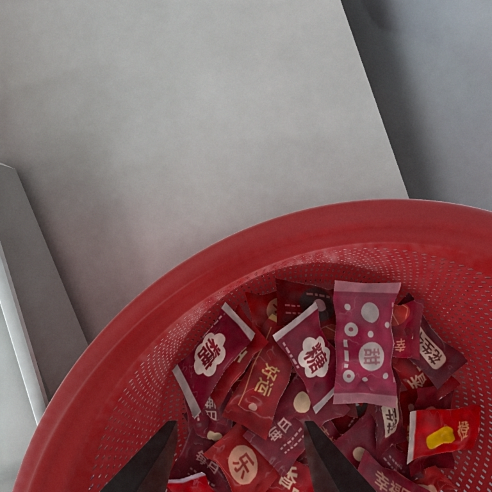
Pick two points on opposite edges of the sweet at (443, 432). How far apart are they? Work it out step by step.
Actual span ≈ 3.6 cm
Opposite edges: (441, 409), (445, 452)
Span in pixels = √((445 − 441)² + (452 − 409)²) = 43 px
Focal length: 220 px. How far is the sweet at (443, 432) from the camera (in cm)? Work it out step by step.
Distance = focal length × actual span ÷ span in pixels = 220 × 3.6 ÷ 43 = 18.4 cm
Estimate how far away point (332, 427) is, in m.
0.199
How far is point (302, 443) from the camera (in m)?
0.177
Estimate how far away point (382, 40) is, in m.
0.261
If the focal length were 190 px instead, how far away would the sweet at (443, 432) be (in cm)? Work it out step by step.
Distance = focal length × actual span ÷ span in pixels = 190 × 3.6 ÷ 43 = 15.9 cm
